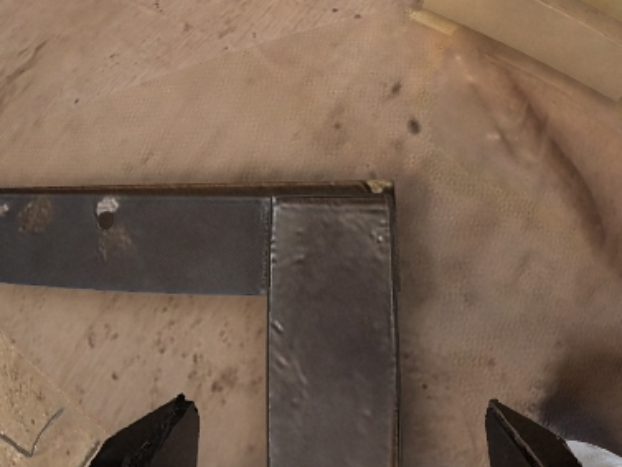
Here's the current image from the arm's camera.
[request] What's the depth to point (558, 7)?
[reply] 14.9 centimeters
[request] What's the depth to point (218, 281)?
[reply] 14.4 centimeters
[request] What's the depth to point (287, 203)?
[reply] 14.4 centimeters
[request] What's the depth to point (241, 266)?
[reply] 14.5 centimeters
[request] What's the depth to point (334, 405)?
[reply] 12.5 centimeters
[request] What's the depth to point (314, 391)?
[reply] 12.7 centimeters
